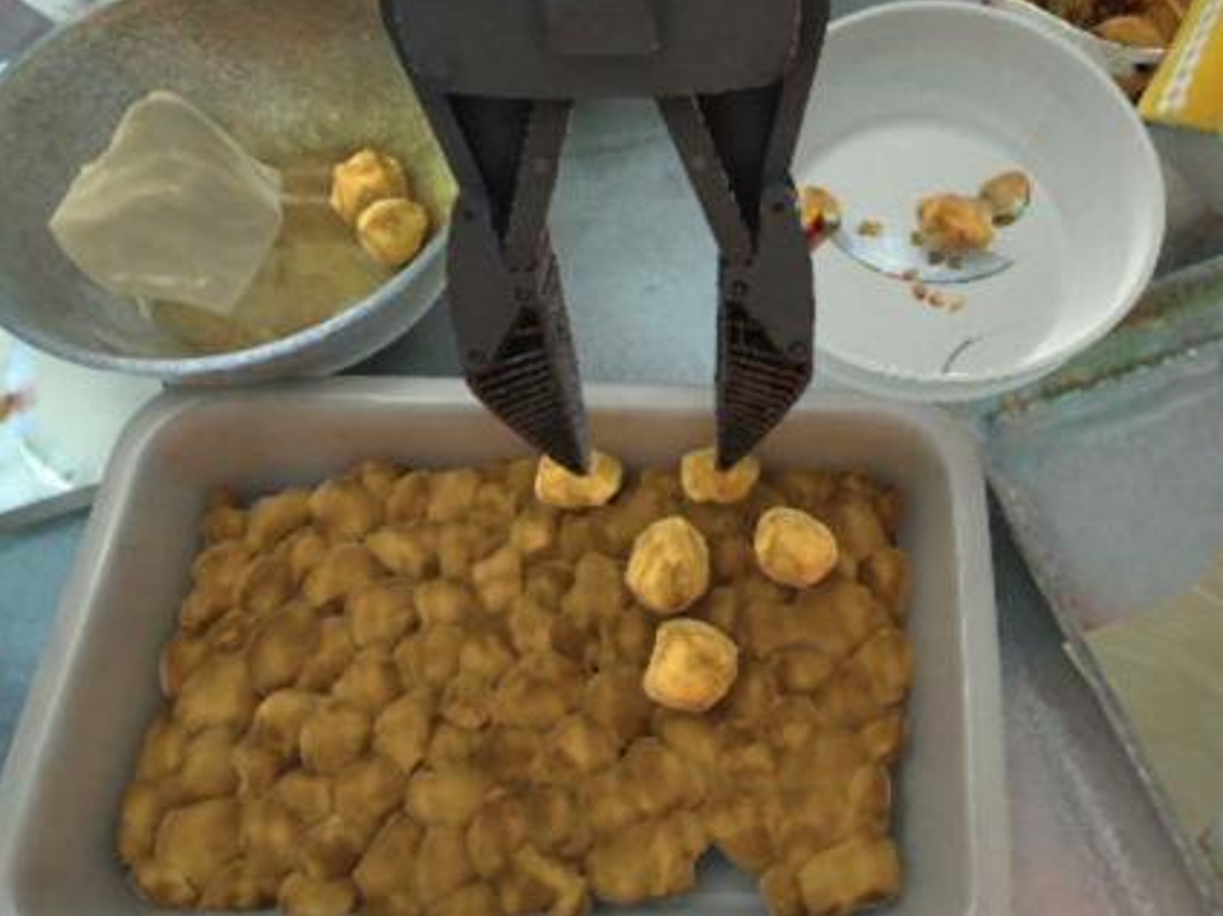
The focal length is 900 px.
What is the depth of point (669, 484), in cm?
34.7
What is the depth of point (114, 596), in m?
0.306
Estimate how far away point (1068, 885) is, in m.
0.311
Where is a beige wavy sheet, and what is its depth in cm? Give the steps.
Location: (163, 180)
Edges: (98, 159), (254, 276)
Size in pixels = √((254 − 98)² + (276 − 159)²) = 195 px
True size ≈ 7.1 cm
Depth = focal length × true size ÷ size in pixels = 900 × 7.1 ÷ 195 = 32.8 cm
